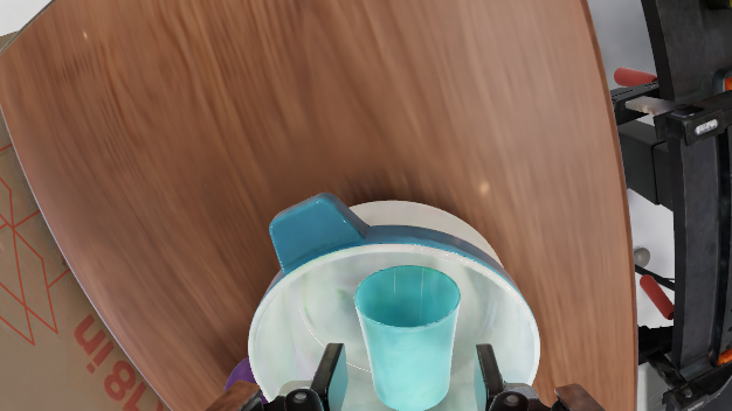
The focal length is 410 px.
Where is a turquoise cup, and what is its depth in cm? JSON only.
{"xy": [392, 307], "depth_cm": 21.1}
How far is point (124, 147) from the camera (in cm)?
17.9
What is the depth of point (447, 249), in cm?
14.5
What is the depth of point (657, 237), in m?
1.115
